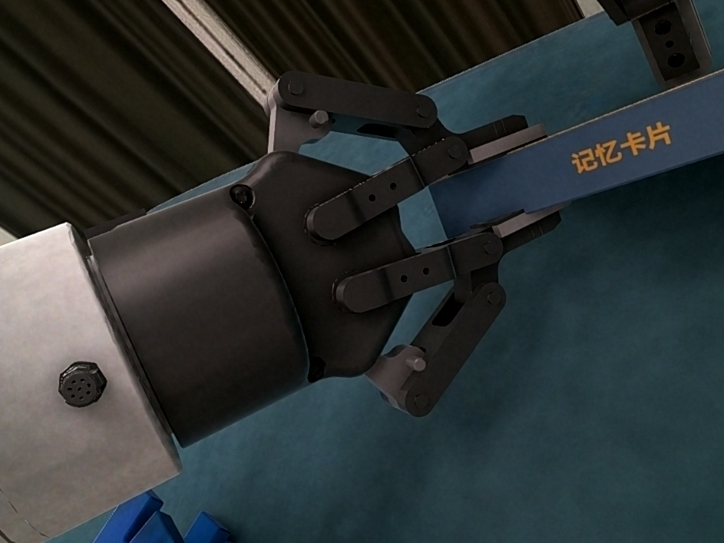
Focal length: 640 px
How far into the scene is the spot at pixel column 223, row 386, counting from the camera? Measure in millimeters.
185

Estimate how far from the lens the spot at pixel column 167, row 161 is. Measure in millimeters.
977

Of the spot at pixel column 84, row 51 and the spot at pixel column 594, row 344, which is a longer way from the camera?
spot at pixel column 84, row 51

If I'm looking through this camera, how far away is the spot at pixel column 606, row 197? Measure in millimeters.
318

